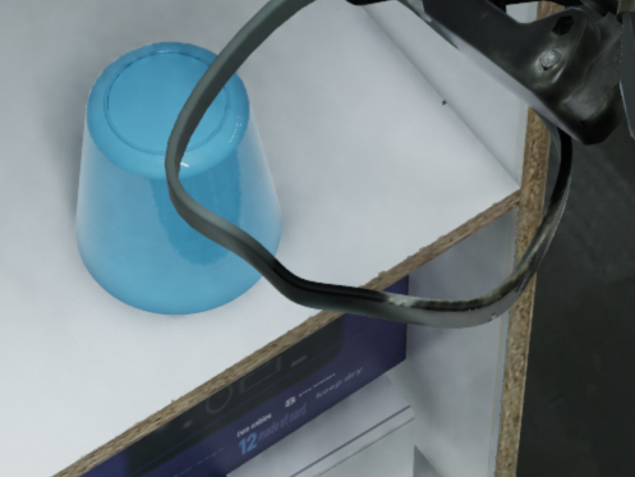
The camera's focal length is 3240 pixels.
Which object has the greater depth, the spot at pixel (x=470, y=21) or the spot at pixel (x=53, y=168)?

spot at pixel (x=53, y=168)

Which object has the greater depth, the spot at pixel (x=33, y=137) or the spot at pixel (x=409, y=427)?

spot at pixel (x=409, y=427)

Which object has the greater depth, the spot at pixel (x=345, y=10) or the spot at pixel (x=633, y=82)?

spot at pixel (x=345, y=10)

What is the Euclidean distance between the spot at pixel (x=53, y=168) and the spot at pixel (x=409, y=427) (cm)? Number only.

28

